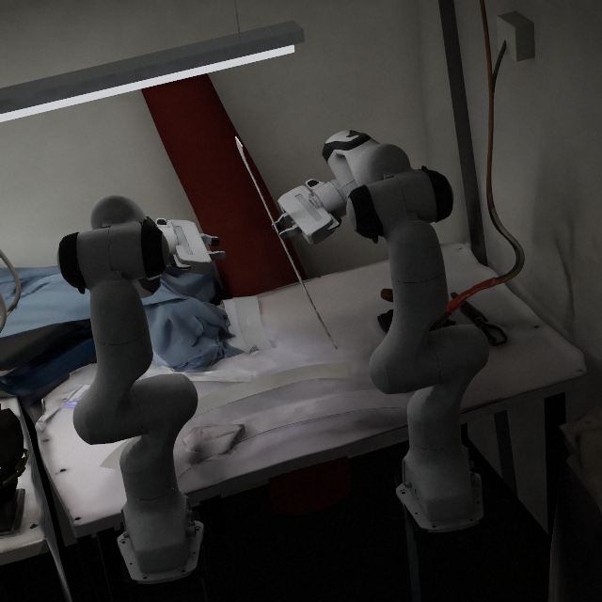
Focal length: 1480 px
camera distance: the spot at (401, 296) less than the spot at (198, 452)? Yes or no?
Answer: yes
Quick one: how much further out is the spot at (448, 310) than the spot at (128, 366)?
Answer: 0.81m
How far away from the viewer does the spot at (164, 473) sit?
Answer: 3.06m
Work out how far the spot at (23, 506) is from the camera's viewpoint.
Answer: 3.26m
Could you estimate how far the spot at (207, 270) is from the camera?
Answer: 3.37m
what is distance between the spot at (207, 270) and the spot at (448, 310)
Answer: 0.68m
